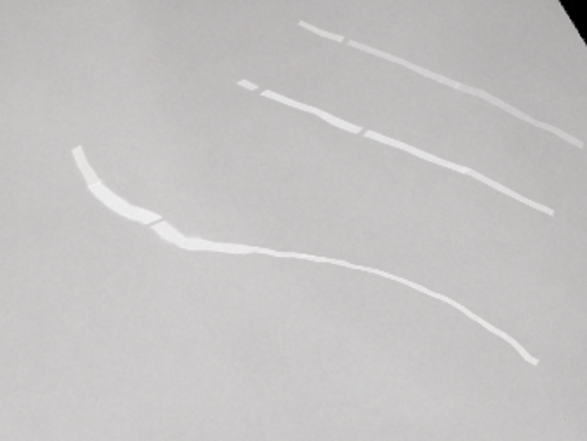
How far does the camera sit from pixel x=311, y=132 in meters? 0.180
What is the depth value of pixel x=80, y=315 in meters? 0.165
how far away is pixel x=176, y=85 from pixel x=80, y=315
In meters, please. 0.030
